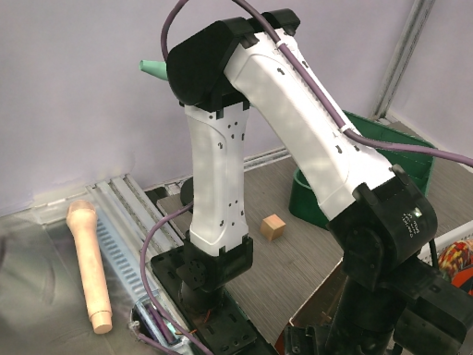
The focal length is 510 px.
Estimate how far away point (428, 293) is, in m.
0.43
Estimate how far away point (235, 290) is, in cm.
80.5
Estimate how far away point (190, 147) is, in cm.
103.3
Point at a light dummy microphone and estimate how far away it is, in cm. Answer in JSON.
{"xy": [101, 308], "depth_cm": 69.9}
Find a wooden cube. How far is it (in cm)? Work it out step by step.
Position in the image: (275, 225)
Edges: (265, 235), (280, 219)
Size in the image = sqrt((280 - 265)**2 + (235 - 219)**2) = 22 px
True size ~ 3.9 cm
Depth = focal length * true size / size in the image = 510 * 3.9 / 22 = 90.4 cm
